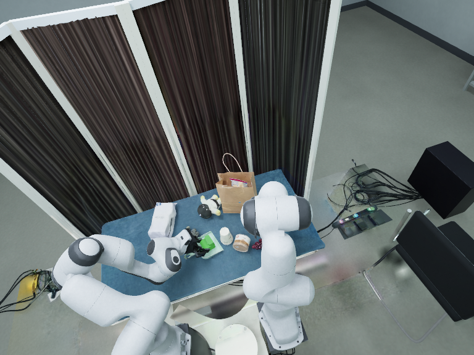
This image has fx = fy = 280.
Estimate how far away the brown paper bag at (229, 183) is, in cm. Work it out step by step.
Real span ≈ 21.4 cm
Opposite edges: (216, 185), (254, 180)
Span in the image = √((254 − 216)² + (185 − 180)²) = 38 px
Distance = focal length × real span ÷ span in the image = 280 × 21.4 ÷ 38 = 157.7 cm
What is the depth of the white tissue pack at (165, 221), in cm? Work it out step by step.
Real span ≈ 13.1 cm
Opposite edges: (152, 219), (174, 223)
Span in the image = √((174 − 152)² + (223 − 219)²) = 22 px
Distance = focal length × real span ÷ span in the image = 280 × 13.1 ÷ 22 = 166.7 cm
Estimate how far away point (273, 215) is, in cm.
81.7
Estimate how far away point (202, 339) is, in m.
1.60
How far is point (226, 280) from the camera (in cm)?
141.1
